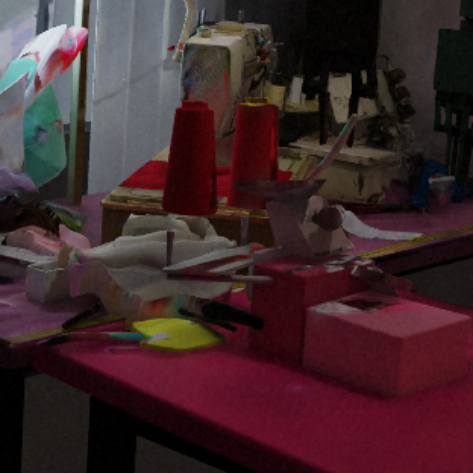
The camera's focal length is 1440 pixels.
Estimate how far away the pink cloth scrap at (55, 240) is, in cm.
191.3
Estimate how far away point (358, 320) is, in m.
1.429
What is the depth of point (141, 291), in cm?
160.9
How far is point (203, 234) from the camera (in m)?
1.752
